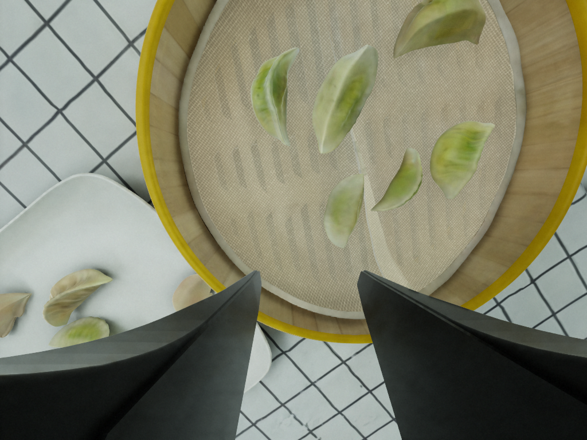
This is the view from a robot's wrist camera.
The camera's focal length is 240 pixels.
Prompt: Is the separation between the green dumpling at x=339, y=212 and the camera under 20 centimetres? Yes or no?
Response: Yes.

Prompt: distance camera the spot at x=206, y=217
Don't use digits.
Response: Seventeen centimetres.

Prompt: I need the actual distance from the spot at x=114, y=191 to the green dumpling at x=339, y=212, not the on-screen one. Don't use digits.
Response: Seventeen centimetres.

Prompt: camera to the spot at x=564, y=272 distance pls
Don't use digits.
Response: Twenty-three centimetres.

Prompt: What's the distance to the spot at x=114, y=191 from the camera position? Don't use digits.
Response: Eighteen centimetres.

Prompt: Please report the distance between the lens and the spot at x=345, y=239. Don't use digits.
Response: Sixteen centimetres.

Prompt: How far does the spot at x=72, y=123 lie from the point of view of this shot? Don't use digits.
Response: Nineteen centimetres.

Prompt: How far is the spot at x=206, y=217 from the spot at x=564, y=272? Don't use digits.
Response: Thirty-four centimetres.

